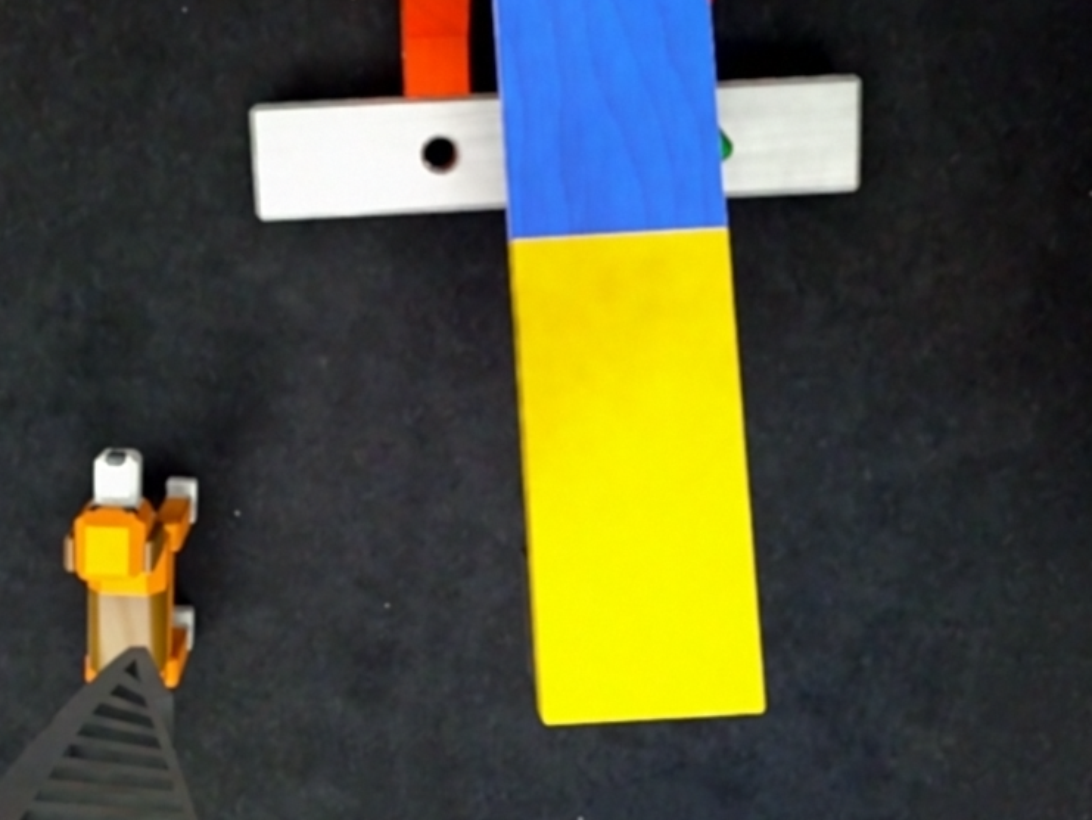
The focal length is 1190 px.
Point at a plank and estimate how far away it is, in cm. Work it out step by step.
Location: (634, 643)
Edges: (507, 220), (725, 203)
Size in the image = sqrt((725 - 507)**2 + (220 - 203)**2) = 219 px
Physical size ~ 2.6 cm
Distance from the camera = focal length * physical size / size in the image = 1190 * 2.6 / 219 = 14.1 cm
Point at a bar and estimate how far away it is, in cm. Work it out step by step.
Location: (335, 139)
Edges: (375, 98), (381, 213)
Size in the image = sqrt((381 - 375)**2 + (213 - 98)**2) = 115 px
Physical size ~ 1.8 cm
Distance from the camera = focal length * physical size / size in the image = 1190 * 1.8 / 115 = 18.6 cm
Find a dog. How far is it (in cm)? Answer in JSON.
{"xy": [121, 574], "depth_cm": 17.3}
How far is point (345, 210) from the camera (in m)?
0.189
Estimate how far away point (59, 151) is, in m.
0.199
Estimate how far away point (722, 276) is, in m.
0.143
